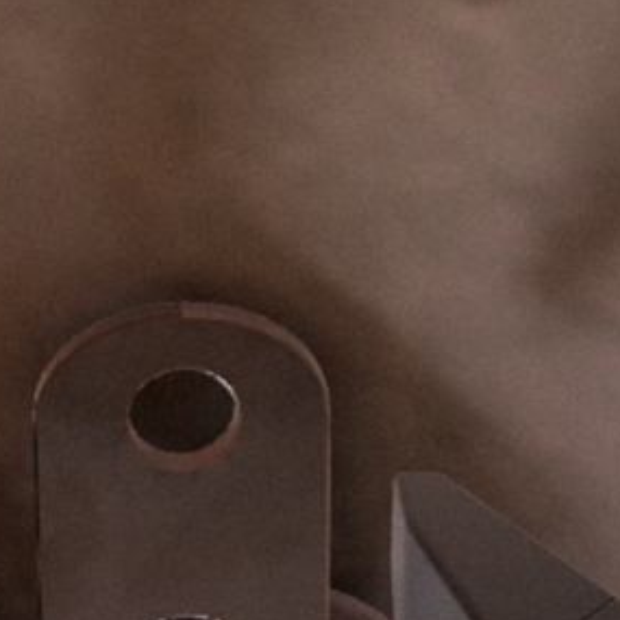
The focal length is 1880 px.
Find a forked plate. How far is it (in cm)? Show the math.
Location: (246, 562)
Edges: (34, 475), (330, 475)
Size in the image = 330 - 34 = 296 px
True size ~ 2.6 cm
Depth = focal length * true size / size in the image = 1880 * 2.6 / 296 = 16.5 cm
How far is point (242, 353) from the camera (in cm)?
16.1
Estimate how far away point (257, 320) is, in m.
0.161
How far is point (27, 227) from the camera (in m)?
0.161
